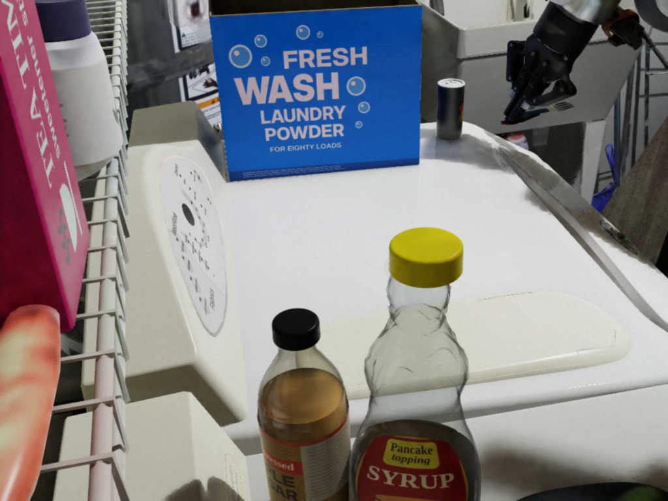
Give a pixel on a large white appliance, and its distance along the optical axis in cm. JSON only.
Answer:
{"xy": [624, 260], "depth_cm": 93.5}

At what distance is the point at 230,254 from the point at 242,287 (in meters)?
0.066

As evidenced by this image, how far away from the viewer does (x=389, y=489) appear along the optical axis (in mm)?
516

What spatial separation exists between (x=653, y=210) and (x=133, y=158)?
213.0cm

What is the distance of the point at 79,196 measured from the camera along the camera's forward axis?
31.5cm

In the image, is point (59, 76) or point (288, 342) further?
point (288, 342)

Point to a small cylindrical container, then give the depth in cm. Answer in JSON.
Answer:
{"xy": [443, 131], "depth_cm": 118.8}

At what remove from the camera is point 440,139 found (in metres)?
1.200

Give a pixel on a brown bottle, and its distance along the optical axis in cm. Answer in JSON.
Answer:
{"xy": [293, 378], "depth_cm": 49.4}

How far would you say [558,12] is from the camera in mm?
1002

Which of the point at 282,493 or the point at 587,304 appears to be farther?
the point at 587,304

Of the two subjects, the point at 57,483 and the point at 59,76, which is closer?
the point at 59,76

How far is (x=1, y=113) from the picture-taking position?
8.81 inches

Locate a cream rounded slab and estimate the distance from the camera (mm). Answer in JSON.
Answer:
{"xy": [498, 340], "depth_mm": 735}

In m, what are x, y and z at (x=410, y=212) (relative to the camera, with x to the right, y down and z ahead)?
(0.101, -0.050, 0.989)

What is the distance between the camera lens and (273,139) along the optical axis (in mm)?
1061

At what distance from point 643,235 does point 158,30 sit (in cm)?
185.1

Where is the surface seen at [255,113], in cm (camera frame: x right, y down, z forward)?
(-10.8, -18.8, 103.7)

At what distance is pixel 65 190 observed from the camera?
28.6 centimetres

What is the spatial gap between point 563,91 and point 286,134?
0.389 m

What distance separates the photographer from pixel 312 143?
3.518 ft
